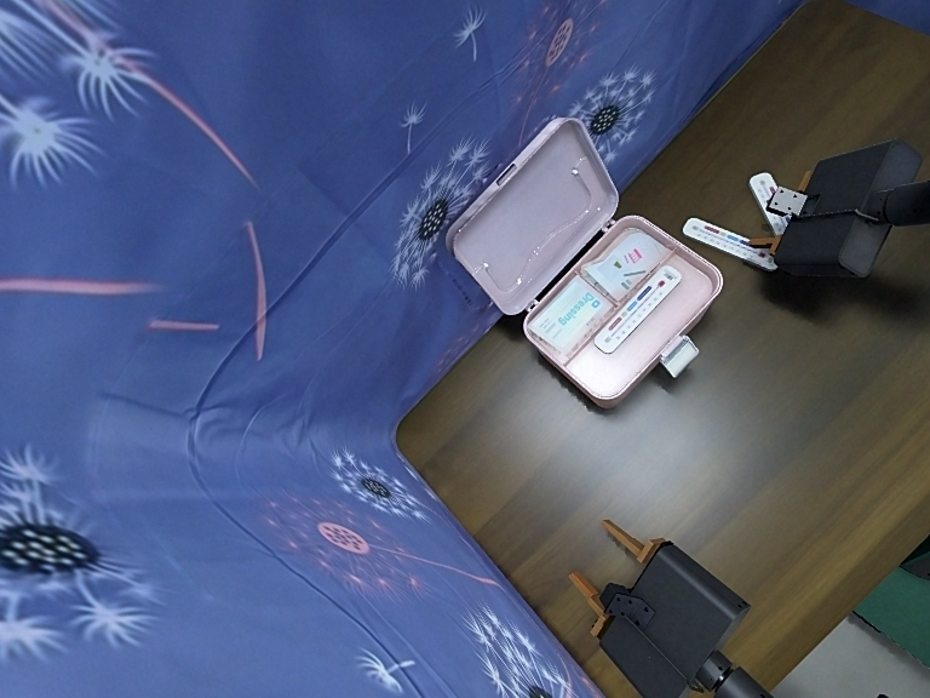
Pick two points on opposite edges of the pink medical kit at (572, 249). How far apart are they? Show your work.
Actual size ≈ 33.5 cm
Endpoints: (502, 173), (682, 370)
Size in the image = sqrt((682 - 502)^2 + (370 - 173)^2) = 267 px
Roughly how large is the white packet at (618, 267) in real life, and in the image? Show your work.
Actual size ≈ 9.4 cm
Endpoints: (600, 285), (652, 237)
Size in the image = sqrt((652 - 600)^2 + (285 - 237)^2) = 71 px
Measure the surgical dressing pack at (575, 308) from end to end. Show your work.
Actual size ≈ 9.5 cm
Endpoints: (546, 340), (594, 289)
Size in the image = sqrt((594 - 546)^2 + (340 - 289)^2) = 70 px
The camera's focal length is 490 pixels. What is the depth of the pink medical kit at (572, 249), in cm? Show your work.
Depth = focal length * actual size / size in the image = 490 * 33.5 / 267 = 61.5 cm
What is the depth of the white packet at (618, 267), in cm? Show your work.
Depth = focal length * actual size / size in the image = 490 * 9.4 / 71 = 64.9 cm
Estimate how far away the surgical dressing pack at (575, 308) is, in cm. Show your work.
Depth = focal length * actual size / size in the image = 490 * 9.5 / 70 = 66.5 cm
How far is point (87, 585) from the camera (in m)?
0.22
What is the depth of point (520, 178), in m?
0.61
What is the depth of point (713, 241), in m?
0.75
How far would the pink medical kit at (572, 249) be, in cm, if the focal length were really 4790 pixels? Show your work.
Depth = focal length * actual size / size in the image = 4790 * 33.5 / 267 = 601.0 cm
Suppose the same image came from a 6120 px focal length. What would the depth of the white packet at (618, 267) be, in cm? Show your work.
Depth = focal length * actual size / size in the image = 6120 * 9.4 / 71 = 810.3 cm
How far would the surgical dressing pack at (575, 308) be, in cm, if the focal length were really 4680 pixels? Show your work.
Depth = focal length * actual size / size in the image = 4680 * 9.5 / 70 = 635.1 cm
